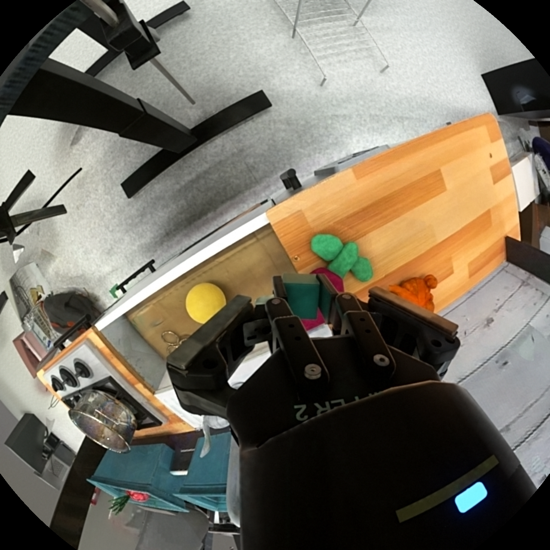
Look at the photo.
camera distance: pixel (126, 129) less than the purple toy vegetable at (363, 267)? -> No.
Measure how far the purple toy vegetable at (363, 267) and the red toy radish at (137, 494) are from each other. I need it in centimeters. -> About 56.3 centimeters.
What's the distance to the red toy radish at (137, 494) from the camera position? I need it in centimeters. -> About 24.7 centimeters.
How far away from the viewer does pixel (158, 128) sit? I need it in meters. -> About 0.404 meters.
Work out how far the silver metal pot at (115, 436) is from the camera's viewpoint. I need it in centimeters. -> About 30.2 centimeters.
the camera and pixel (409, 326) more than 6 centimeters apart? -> Yes.
